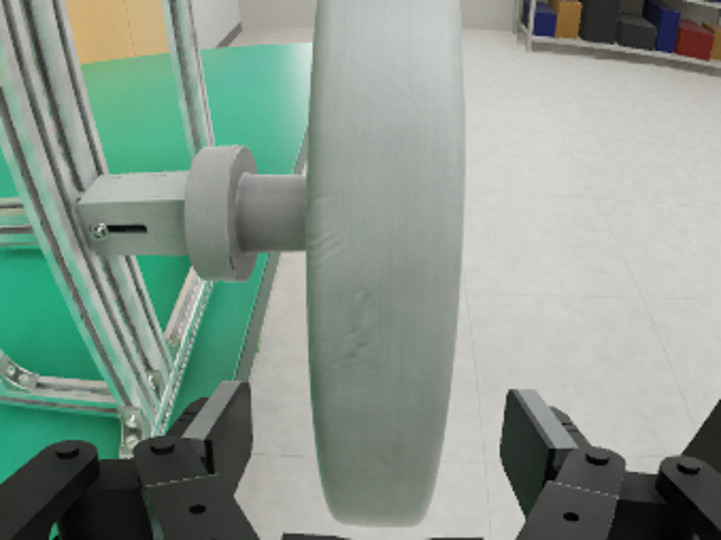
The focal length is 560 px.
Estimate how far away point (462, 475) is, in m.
1.237
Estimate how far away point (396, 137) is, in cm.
11.8
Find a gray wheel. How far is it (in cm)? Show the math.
Pixel: (373, 175)
Edges: (306, 204), (465, 204)
Apparent size = 465 - 306 = 159 px
Real size: about 3.5 cm
Depth = focal length * real size / apparent size = 560 * 3.5 / 159 = 12.3 cm
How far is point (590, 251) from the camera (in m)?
1.842
